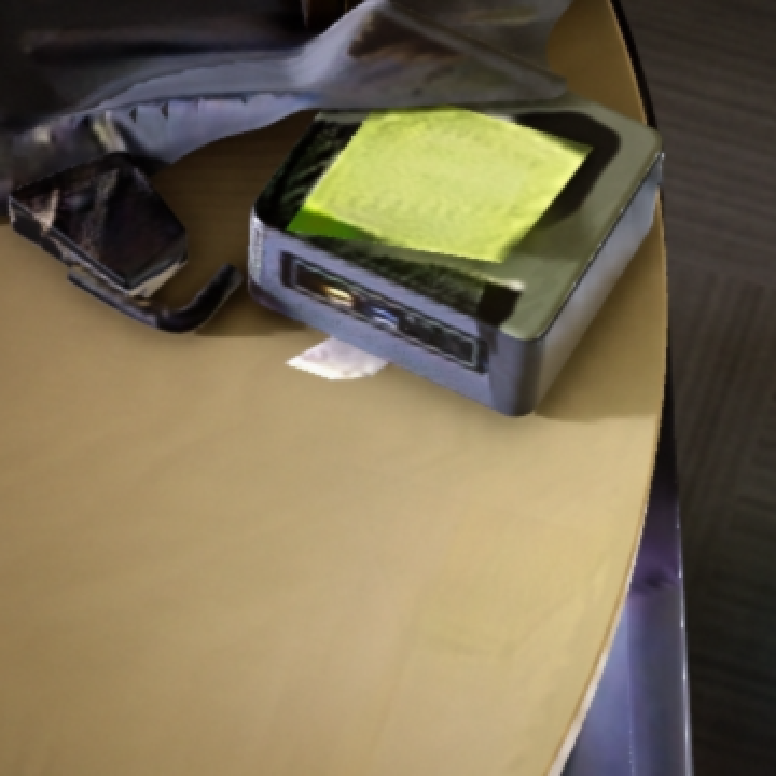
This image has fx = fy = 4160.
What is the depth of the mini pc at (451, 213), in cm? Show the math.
Actual size ≈ 12.4 cm
Endpoints: (297, 143), (612, 286)
Size in pixels = sqrt((612 - 297)^2 + (286 - 143)^2) = 346 px
Distance from the camera = focal length * actual size / size in pixels = 4160 * 12.4 / 346 = 149.1 cm
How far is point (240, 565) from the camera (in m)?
1.436
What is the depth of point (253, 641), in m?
1.418
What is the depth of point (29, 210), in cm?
149.5
